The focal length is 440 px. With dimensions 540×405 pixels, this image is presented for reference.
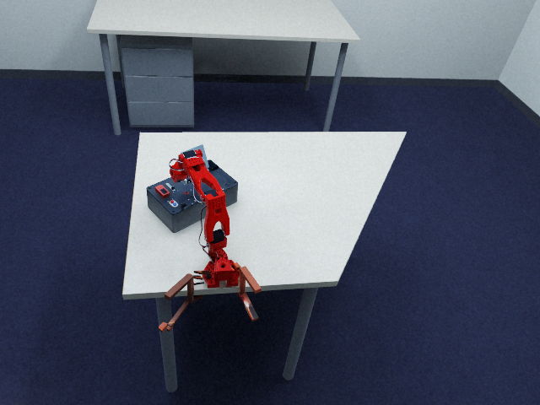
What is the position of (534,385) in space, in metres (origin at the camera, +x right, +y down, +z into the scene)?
(1.142, 0.789, 1.907)

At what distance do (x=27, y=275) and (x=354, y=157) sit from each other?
158.8cm

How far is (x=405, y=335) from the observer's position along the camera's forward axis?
202.8 cm

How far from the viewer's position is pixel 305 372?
6.051 feet

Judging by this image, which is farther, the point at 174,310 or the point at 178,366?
the point at 174,310

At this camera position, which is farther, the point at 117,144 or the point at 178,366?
the point at 117,144

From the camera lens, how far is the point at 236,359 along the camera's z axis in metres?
1.85

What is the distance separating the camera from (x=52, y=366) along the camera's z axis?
5.756ft

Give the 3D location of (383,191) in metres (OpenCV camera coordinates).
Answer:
(0.720, -0.067, 2.802)

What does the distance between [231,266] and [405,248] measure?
4.816 feet

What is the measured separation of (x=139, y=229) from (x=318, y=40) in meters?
1.84

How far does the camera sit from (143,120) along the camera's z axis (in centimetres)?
295.8

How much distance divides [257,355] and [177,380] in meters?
0.34

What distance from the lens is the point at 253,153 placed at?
67.73 inches

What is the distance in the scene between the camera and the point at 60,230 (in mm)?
2287

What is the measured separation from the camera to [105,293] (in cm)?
203.3

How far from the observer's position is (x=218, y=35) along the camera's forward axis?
2573 millimetres

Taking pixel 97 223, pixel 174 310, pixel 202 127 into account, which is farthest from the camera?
pixel 202 127

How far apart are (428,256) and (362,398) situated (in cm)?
94.7

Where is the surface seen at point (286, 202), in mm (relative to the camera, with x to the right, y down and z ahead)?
(57, 1, 1522)

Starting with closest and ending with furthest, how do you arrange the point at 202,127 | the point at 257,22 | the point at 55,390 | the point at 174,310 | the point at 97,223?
the point at 55,390 < the point at 174,310 < the point at 97,223 < the point at 257,22 < the point at 202,127

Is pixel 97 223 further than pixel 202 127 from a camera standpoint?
No

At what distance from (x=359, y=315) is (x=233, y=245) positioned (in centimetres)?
99.4
